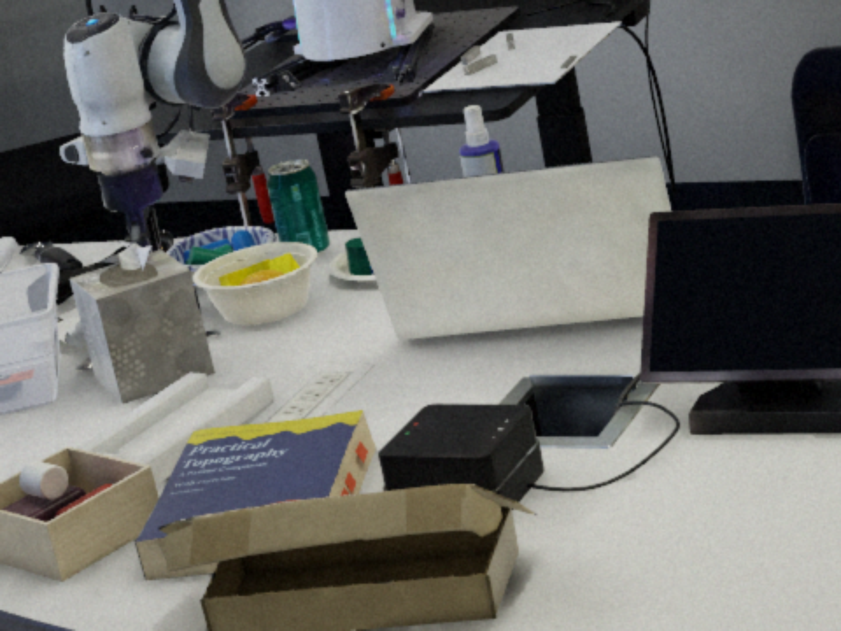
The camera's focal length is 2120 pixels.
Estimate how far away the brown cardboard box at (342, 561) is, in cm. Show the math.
Physical size ≈ 27.2 cm
Endpoints: (214, 572), (518, 547)
Size in pixels = √((518 − 214)² + (572 − 547)²) = 305 px
Depth = focal length × physical size ÷ size in pixels = 2120 × 27.2 ÷ 305 = 189.1 cm
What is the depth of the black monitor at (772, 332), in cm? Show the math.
Physical size ≈ 22.3 cm
Endpoints: (772, 206), (772, 434)
Size in pixels = 434 − 206 = 228 px
Depth = focal length × physical size ÷ size in pixels = 2120 × 22.3 ÷ 228 = 207.4 cm
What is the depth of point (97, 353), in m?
2.431
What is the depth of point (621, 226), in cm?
227.7
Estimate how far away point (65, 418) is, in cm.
238.6
